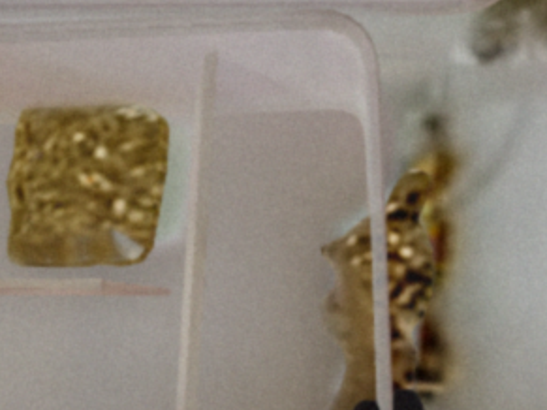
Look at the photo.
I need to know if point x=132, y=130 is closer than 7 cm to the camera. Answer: no
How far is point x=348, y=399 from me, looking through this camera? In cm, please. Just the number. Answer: 13.9
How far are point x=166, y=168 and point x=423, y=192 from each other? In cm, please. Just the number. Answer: 4.8
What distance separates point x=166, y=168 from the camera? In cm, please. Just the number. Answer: 15.4
